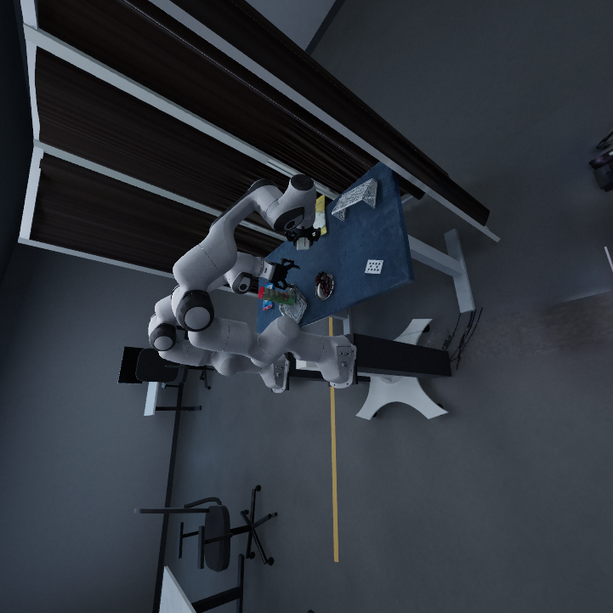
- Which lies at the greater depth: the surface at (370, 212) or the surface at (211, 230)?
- The surface at (370, 212) lies farther out.
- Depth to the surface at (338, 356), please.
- The depth is 117.1cm.
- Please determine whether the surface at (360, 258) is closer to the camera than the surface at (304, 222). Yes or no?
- no
